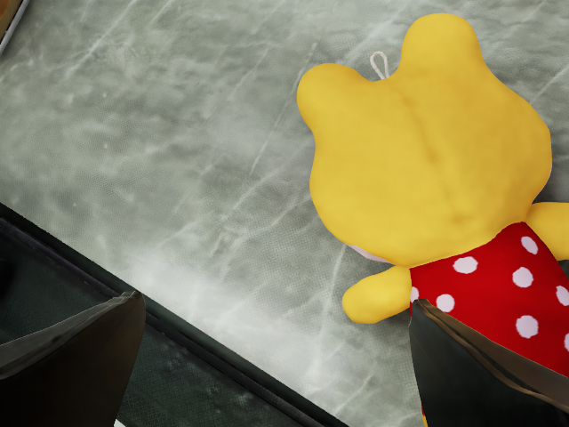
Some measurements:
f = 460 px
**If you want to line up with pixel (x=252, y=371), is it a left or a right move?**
Left

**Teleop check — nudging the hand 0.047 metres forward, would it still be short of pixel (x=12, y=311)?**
Yes

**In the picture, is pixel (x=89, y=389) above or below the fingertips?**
Below

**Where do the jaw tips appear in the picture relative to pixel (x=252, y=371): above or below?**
Above

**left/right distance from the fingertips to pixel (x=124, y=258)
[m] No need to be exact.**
Left by 0.12 metres

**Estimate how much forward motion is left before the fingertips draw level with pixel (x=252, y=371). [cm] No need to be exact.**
8 centimetres

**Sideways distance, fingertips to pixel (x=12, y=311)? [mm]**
Left by 211 millimetres

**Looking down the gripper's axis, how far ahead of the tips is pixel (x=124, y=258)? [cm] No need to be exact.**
12 centimetres

